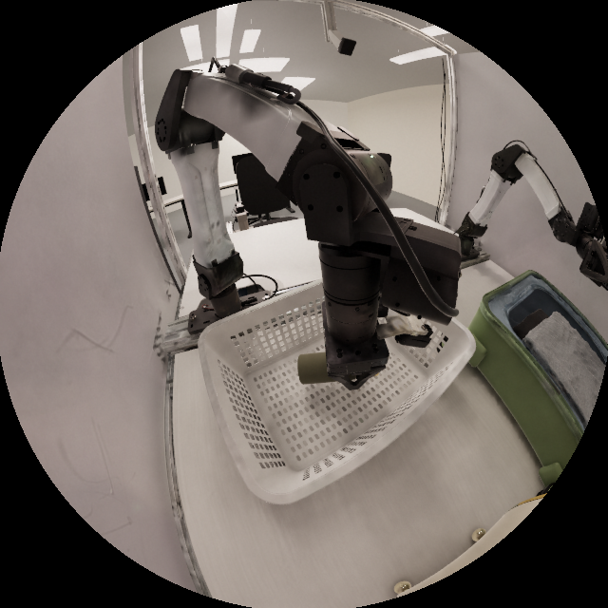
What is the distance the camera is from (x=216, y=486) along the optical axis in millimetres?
204

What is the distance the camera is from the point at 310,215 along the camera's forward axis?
0.457 feet

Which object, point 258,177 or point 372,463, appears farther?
point 258,177

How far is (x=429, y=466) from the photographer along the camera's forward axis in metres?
0.20

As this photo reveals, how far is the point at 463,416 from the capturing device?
0.25m

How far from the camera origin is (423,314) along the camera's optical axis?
14.3 centimetres

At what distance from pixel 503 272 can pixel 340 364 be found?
0.83 m

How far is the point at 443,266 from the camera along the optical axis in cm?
12.1

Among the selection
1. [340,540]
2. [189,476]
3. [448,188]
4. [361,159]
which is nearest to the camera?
[361,159]

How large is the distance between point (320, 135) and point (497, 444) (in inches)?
18.39

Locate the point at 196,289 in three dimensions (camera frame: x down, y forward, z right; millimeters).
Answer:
(-42, 552, -308)

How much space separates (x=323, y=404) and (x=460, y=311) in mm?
407

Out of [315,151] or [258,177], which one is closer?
[315,151]

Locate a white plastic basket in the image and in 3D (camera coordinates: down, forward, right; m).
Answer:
[250,469], at (0.154, 0.151, -0.050)

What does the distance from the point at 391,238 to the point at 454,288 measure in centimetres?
5.5

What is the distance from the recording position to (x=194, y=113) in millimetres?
143

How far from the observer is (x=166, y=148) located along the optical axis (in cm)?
18.2

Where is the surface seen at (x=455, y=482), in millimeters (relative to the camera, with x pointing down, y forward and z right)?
(257, 171, 219)

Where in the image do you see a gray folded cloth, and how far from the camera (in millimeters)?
(541, 341), 189 millimeters
